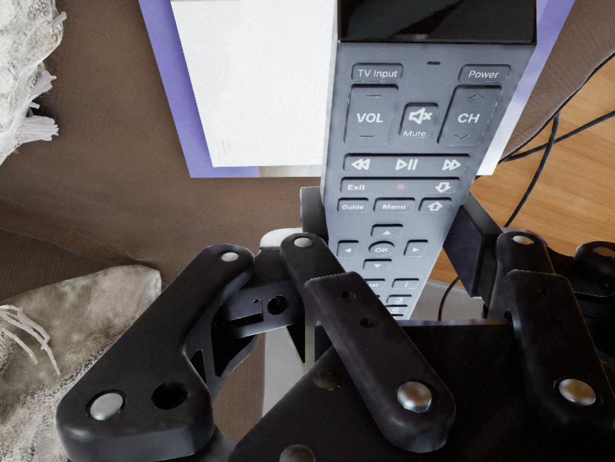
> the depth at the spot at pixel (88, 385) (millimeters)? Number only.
80
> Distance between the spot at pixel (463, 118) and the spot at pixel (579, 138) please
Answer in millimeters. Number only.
1139
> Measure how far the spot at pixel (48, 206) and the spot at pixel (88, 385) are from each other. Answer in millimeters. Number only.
418
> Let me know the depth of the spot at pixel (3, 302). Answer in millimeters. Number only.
436
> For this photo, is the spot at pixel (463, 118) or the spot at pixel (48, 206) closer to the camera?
spot at pixel (463, 118)
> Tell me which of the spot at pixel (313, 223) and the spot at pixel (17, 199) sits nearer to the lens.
spot at pixel (313, 223)
